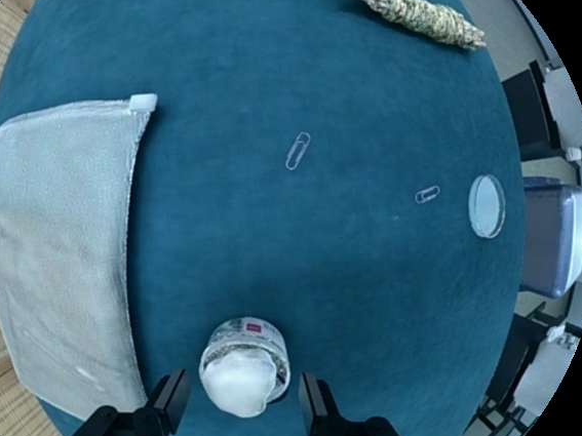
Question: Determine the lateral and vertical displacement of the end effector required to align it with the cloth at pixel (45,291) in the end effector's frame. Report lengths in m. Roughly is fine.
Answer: Left 0.16m, then up 0.04m.

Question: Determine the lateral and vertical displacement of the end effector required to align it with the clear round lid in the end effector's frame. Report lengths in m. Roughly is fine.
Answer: Right 0.23m, then up 0.11m.

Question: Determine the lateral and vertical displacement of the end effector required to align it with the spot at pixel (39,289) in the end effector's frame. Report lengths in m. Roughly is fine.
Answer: Left 0.16m, then up 0.04m.

